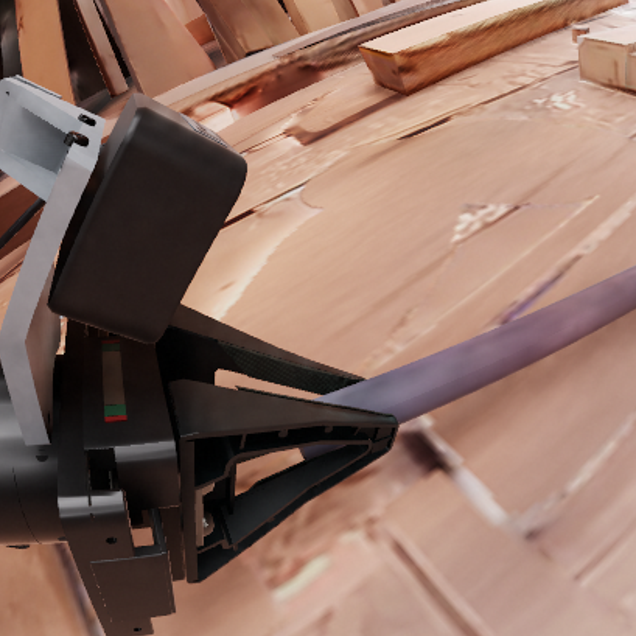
**Question:** Give the 3D distance separating pixel (182, 159) and the long light wood plank at (437, 56). No need to be exact.
**Answer:** Roughly 61 centimeters

**Question:** between pixel (401, 87) and pixel (577, 316) which is further from camera
**Answer:** Pixel (401, 87)

**Question:** Tell me how far it is between pixel (327, 377) and pixel (201, 142). No need to be exact.
**Answer:** Roughly 10 centimeters

**Question:** Which of these two is further from the camera: the long light wood plank at (437, 56), pixel (201, 142)?
**Answer:** The long light wood plank at (437, 56)

**Question:** depth of pixel (510, 45)
No need to be exact.
**Answer:** Roughly 63 centimeters

**Question:** Say the depth of pixel (188, 562). No need to be exact.
**Answer:** Roughly 12 centimeters

**Question:** Range to pixel (327, 377)? No need to be exact.
**Answer:** Roughly 17 centimeters

